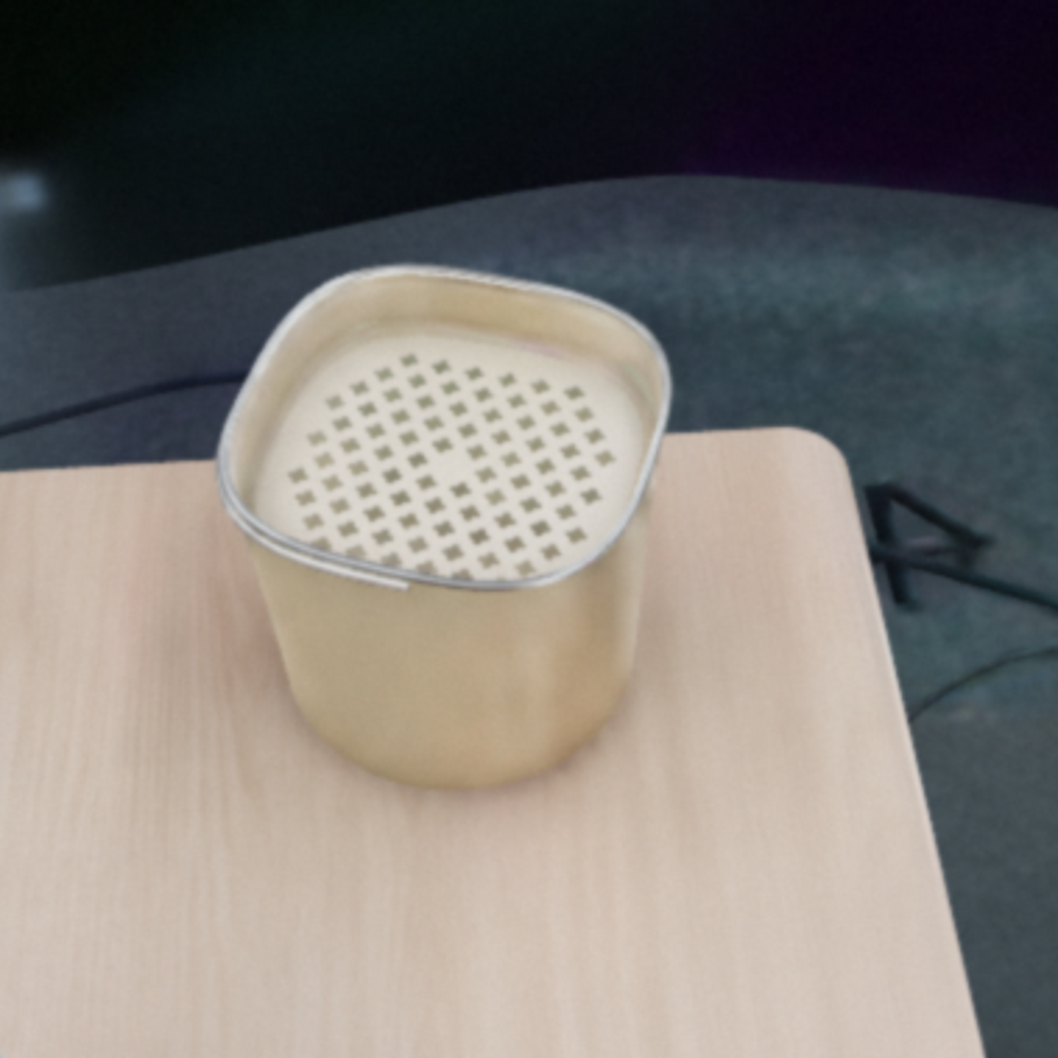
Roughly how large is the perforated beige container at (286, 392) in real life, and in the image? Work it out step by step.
Real span ~ 14.5 cm
Edge pixels: (246, 381), (653, 471)
Span in the image = sqrt((653 - 246)**2 + (471 - 381)**2) = 417 px
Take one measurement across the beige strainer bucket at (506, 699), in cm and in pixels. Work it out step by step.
Real span ~ 13.0 cm
Edge pixels: (271, 615), (636, 626)
Span in the image = sqrt((636 - 271)**2 + (626 - 615)**2) = 365 px
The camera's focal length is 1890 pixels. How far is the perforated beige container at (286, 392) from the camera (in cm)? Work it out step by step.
Distance from the camera = focal length * real span / span in the image = 1890 * 14.5 / 417 = 65.7 cm
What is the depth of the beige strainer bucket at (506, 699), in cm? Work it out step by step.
Distance from the camera = focal length * real span / span in the image = 1890 * 13.0 / 365 = 67.3 cm
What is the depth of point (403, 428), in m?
0.67
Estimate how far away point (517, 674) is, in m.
0.64
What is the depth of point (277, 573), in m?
0.63
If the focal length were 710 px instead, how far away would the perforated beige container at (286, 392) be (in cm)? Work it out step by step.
Distance from the camera = focal length * real span / span in the image = 710 * 14.5 / 417 = 24.7 cm
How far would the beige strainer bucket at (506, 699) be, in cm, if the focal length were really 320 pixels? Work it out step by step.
Distance from the camera = focal length * real span / span in the image = 320 * 13.0 / 365 = 11.4 cm
